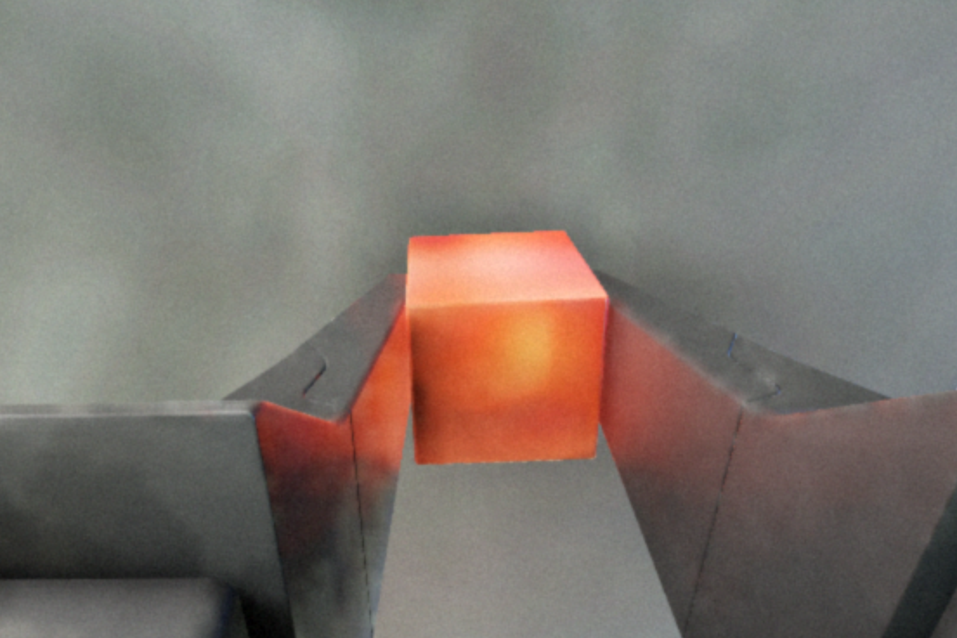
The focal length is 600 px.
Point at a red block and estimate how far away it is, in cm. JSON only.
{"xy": [519, 330], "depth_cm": 8.9}
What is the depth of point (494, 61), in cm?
12.3
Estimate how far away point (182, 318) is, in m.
0.15
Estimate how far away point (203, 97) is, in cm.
12.6
